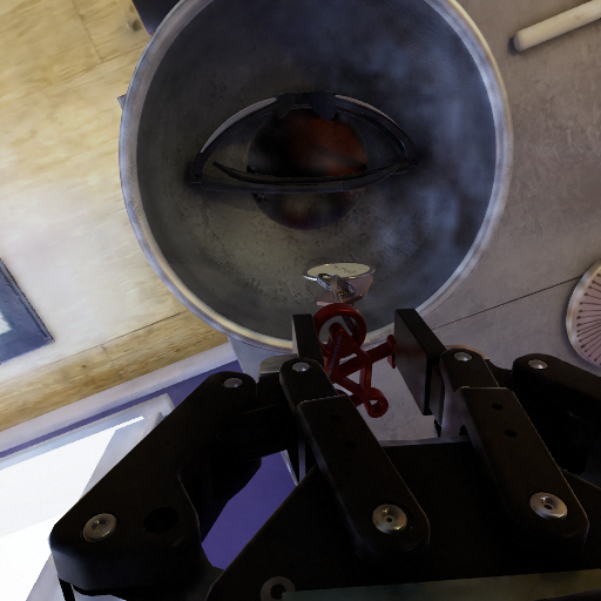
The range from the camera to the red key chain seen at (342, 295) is 183 millimetres.
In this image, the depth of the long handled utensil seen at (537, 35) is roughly 281 millimetres.
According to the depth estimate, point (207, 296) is 262 millimetres from the camera.
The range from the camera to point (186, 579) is 77 millimetres.
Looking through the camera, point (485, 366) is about 122 millimetres away.
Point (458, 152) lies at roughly 268 millimetres from the camera.
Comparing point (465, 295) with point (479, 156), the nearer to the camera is point (479, 156).
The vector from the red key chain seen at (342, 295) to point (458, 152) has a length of 140 millimetres.
